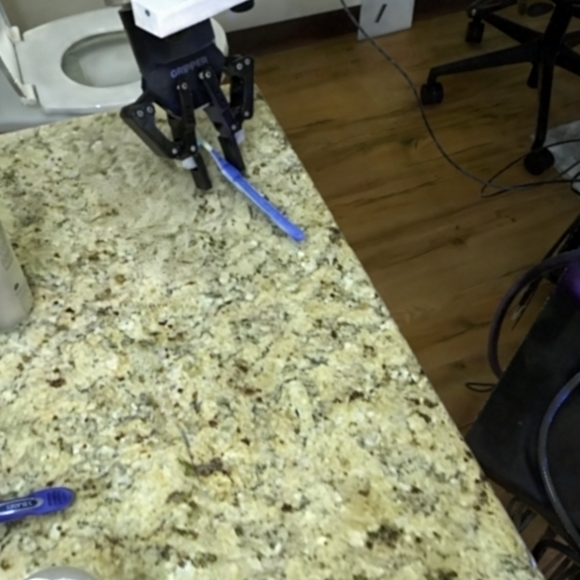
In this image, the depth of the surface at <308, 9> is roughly 208 cm.
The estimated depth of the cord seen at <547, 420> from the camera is 64 cm.
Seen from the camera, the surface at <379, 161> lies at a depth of 188 cm.
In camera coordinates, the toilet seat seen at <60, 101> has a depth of 132 cm.
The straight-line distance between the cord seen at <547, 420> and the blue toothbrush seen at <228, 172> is 37 cm.
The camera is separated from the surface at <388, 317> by 59 cm.
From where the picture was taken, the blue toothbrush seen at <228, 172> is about 65 cm away.
